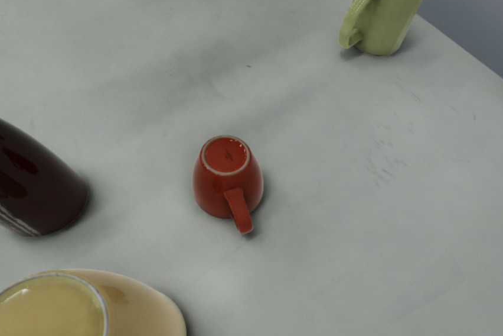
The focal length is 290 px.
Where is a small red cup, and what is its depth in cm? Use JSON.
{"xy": [214, 180], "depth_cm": 22.1}
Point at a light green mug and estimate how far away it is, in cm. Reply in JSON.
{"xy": [380, 17], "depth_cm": 34.2}
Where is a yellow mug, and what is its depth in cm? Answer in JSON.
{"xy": [55, 332], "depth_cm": 12.2}
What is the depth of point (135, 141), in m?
0.283
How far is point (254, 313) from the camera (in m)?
0.232
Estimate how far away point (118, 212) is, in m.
0.251
